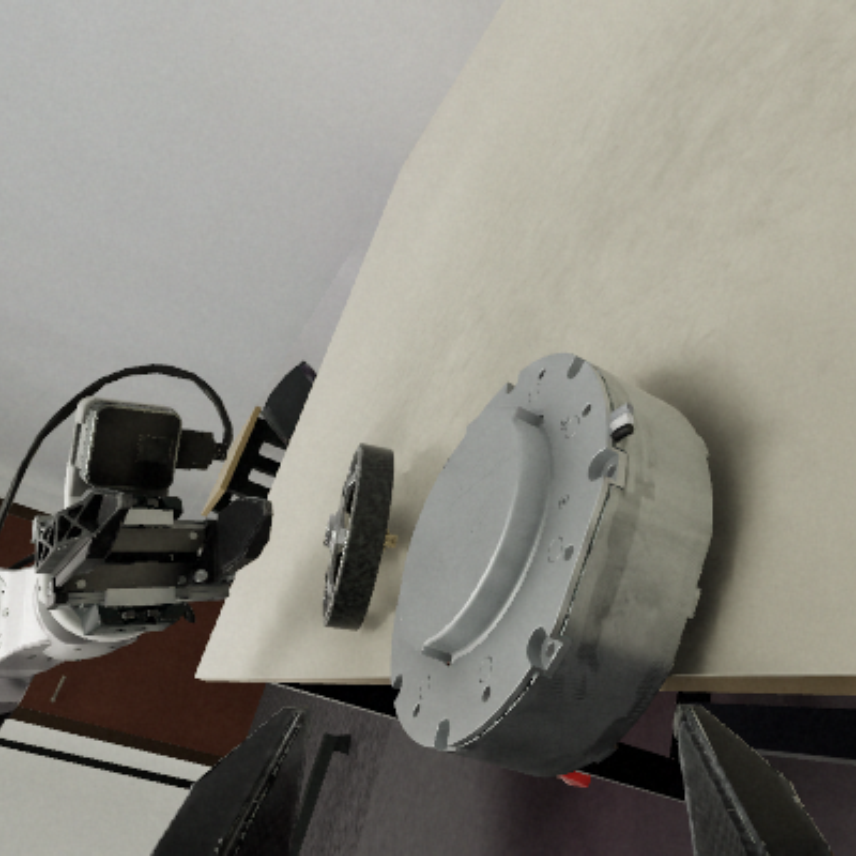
### How much more forward travel do the fingers need to be level with the silver spoked rotor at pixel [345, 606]? I need it in millimeters.
Approx. 156 mm

### Relative to my gripper, is the motor housing on the left or the right?
Right

### How far forward along the gripper's axis does the motor housing sit relative to the gripper's fingertips? I need it in millimeters.
Approx. 33 mm

### Forward distance along the gripper's pointing direction, fingertips to the spot at pixel [846, 311]? I need it in millimeters.
Approx. 65 mm

### Is the spot at pixel [846, 311] within 40 mm of the gripper's line of approach? Yes or no?
No

### For alignment with the silver spoked rotor, is a left correction of the hand required? Yes or no?
Yes

### how much left or right till im lined up with the spot at pixel [726, 655]
I need it in millimeters.
Right by 43 mm

### State the distance between the gripper fingertips and the spot at pixel [679, 685]. I need it in millimeters.
Approx. 64 mm

